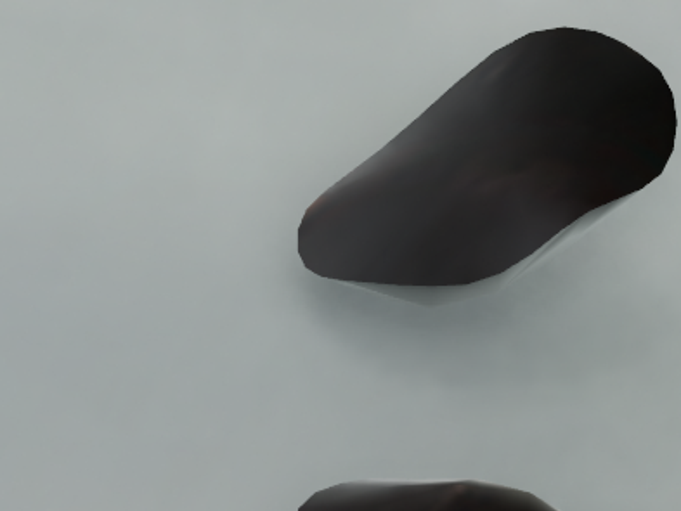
Q1. Camera-to-point (167,146) range?
[1] 329 centimeters
[2] 79 centimeters
[3] 162 centimeters
[4] 669 centimeters
A1. [2]

Q2. What's the distance to point (673,73) from the camera position?
[1] 82 centimeters
[2] 120 centimeters
[3] 55 centimeters
[4] 178 centimeters
A2. [1]

Q3. Say the depth of point (588,492).
[1] 138 centimeters
[2] 38 centimeters
[3] 73 centimeters
A3. [3]

Q4. How far from the camera would you say point (298,213) is?
[1] 78 centimeters
[2] 40 centimeters
[3] 21 centimeters
A4. [1]

Q5. Q: distance between point (673,73) and point (609,428)?
[1] 4 centimeters
[2] 6 centimeters
[3] 9 centimeters
[4] 3 centimeters
A5. [3]

